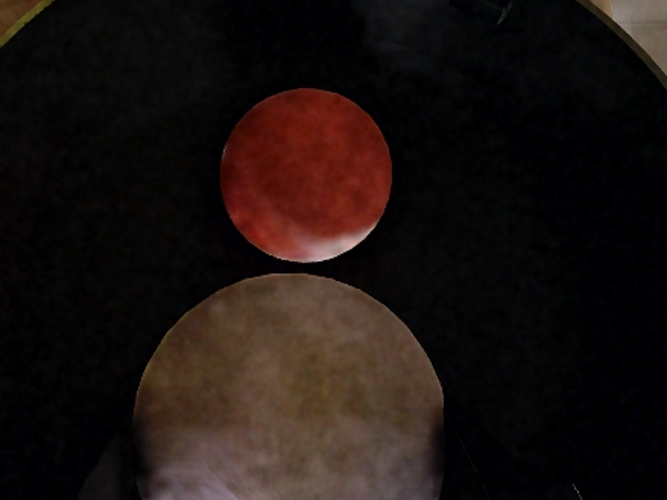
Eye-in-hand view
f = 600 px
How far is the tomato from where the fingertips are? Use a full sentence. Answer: From the end effector fingertips to the tomato it is 5.7 centimeters.
